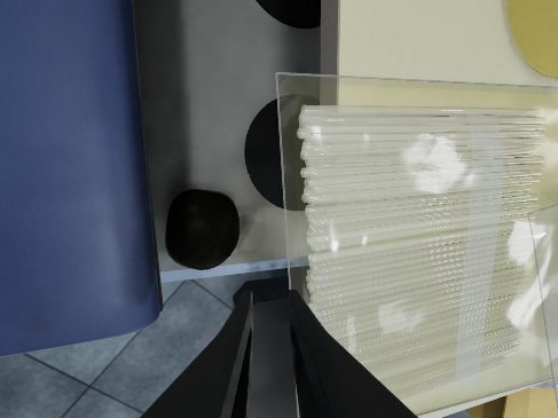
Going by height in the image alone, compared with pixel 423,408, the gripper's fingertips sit higher.
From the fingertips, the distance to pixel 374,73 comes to 6.4 inches.
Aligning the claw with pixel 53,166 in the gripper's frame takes 13.2 inches to the left and 0.7 inches down.
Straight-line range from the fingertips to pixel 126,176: 16.1 inches.
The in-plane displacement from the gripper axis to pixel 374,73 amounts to 2.8 inches to the right and 3.7 inches up.
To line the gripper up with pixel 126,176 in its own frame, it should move 9.6 inches to the left and 1.8 inches down.
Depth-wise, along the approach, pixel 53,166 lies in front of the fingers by 11.6 inches.
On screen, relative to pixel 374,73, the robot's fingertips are lower.
